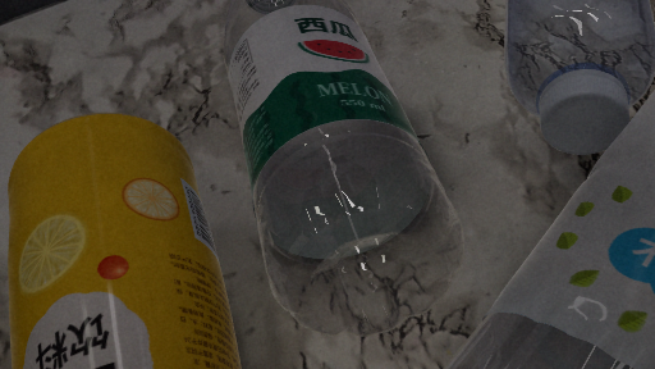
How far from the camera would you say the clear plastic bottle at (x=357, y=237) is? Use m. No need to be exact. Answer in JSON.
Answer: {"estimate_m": 0.20}
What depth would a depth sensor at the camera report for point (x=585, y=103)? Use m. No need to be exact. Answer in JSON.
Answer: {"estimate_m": 0.24}
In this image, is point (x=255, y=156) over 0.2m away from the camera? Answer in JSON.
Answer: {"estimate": true}
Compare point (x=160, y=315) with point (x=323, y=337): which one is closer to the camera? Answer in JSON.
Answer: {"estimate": "point (x=160, y=315)"}
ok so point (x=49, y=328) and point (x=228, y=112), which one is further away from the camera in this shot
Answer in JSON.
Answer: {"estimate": "point (x=228, y=112)"}
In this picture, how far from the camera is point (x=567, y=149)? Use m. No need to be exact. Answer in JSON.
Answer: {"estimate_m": 0.26}
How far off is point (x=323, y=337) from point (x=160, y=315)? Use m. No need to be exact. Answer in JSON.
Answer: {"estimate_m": 0.07}
